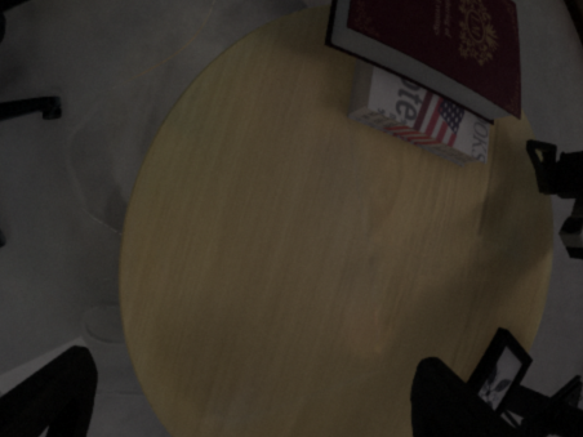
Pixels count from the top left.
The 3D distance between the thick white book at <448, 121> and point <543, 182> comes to 185 mm.
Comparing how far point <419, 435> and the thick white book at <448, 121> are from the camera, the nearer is point <419, 435>.
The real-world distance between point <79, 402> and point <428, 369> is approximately 94 mm.
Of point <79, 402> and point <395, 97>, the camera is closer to point <79, 402>.
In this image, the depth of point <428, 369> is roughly 93 mm.
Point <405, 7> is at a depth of 287 mm.
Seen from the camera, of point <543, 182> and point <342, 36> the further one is point <543, 182>.
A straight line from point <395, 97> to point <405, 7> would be 85 mm long.
